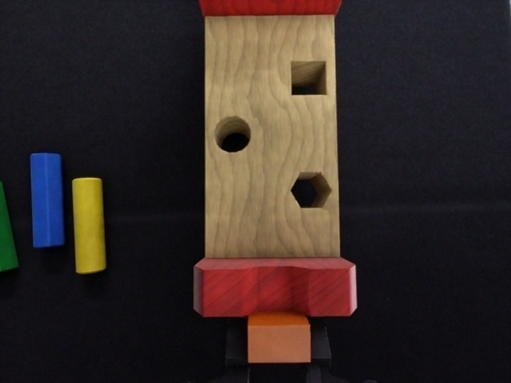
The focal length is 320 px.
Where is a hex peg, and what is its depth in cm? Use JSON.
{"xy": [50, 183], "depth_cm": 18.2}
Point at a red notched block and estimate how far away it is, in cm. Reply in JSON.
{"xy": [235, 279], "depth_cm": 10.8}
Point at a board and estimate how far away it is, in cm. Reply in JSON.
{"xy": [245, 67], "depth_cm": 14.0}
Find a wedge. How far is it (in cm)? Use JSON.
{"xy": [262, 340], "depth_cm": 10.0}
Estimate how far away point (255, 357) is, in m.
0.100
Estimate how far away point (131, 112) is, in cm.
19.8
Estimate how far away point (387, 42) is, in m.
0.200
